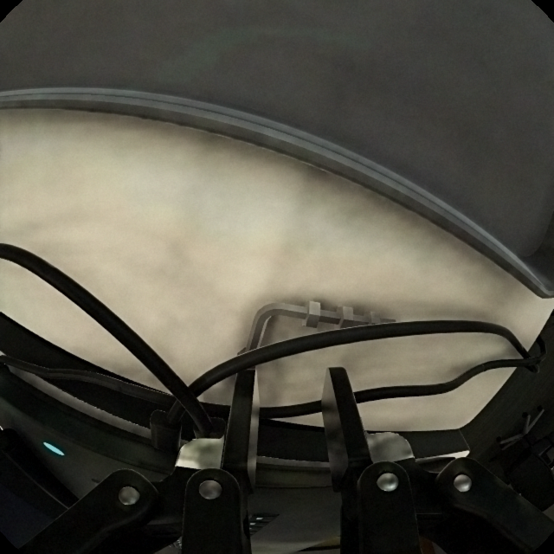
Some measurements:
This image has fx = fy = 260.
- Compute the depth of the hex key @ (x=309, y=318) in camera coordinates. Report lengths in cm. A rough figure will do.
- 8 cm
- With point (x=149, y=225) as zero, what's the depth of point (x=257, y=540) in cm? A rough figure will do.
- 8 cm
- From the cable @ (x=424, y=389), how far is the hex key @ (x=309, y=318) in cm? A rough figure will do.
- 6 cm
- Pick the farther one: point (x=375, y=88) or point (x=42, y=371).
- point (x=42, y=371)
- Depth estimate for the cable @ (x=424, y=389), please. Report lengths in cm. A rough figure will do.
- 9 cm
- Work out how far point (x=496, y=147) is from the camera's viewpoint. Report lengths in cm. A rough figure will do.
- 6 cm
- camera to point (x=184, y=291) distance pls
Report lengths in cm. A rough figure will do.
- 9 cm
